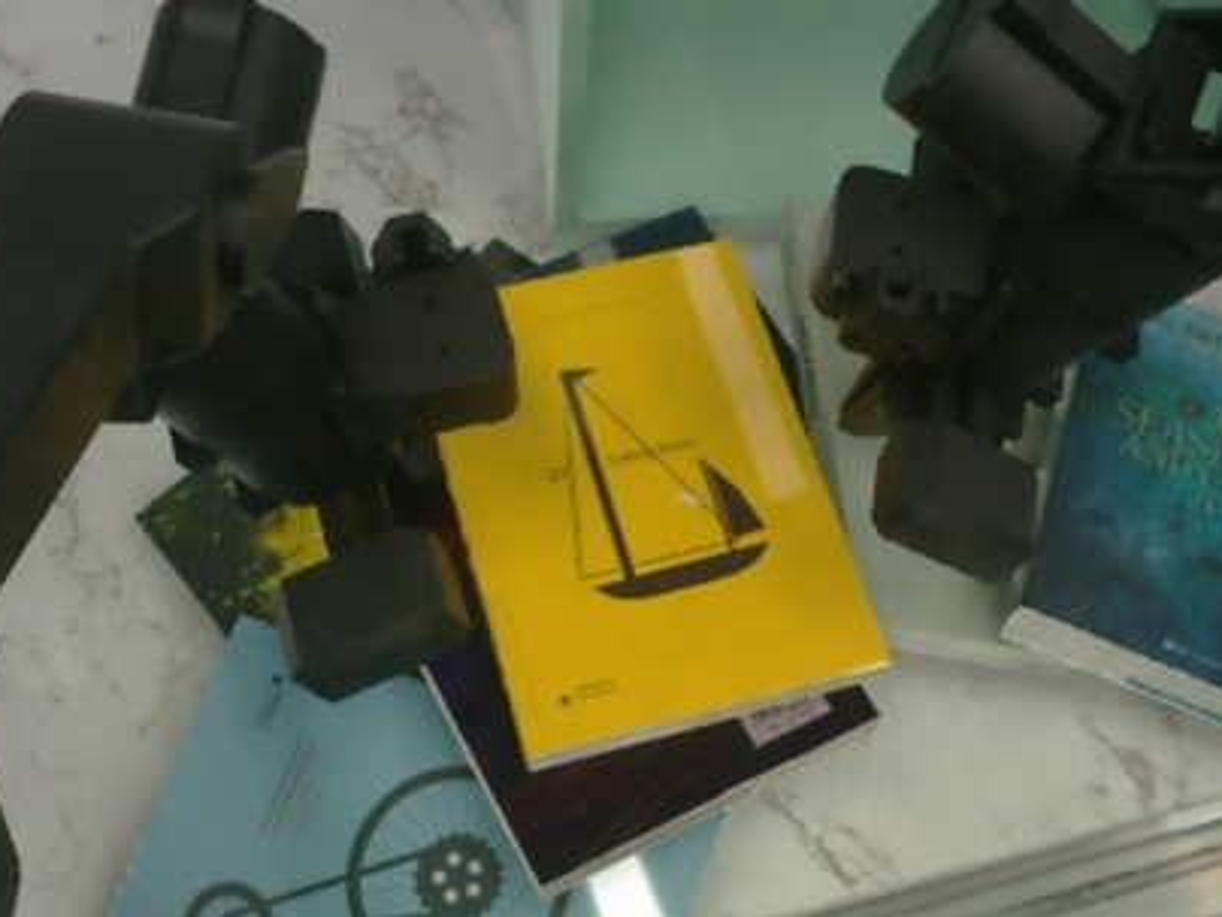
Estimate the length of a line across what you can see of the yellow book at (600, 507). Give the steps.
True size ≈ 14.8 cm
Opposite edges: (466, 545), (810, 449)
Apparent size = √((810 − 466)² + (545 − 449)²) = 357 px
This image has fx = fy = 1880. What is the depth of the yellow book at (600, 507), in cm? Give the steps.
Depth = focal length × true size ÷ apparent size = 1880 × 14.8 ÷ 357 = 77.9 cm
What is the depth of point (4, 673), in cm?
80.4
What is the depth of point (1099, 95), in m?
0.60
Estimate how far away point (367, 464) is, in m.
0.65
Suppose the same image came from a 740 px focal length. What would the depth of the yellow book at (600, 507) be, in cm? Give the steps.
Depth = focal length × true size ÷ apparent size = 740 × 14.8 ÷ 357 = 30.7 cm
